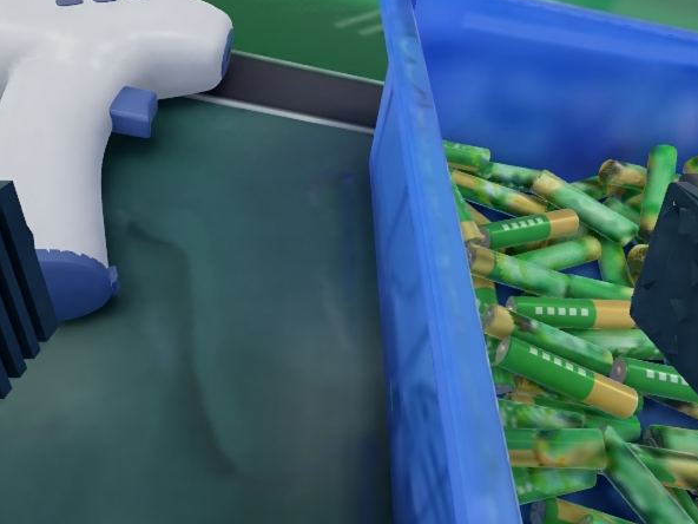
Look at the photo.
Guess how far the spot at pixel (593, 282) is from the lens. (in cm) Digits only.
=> 20.0
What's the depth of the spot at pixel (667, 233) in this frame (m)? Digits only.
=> 0.074
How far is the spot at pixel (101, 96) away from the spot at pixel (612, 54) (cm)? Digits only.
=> 18.8
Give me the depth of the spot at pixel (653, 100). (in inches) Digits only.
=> 8.6
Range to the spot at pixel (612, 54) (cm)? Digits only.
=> 20.2
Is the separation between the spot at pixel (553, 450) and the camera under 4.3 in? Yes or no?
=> no
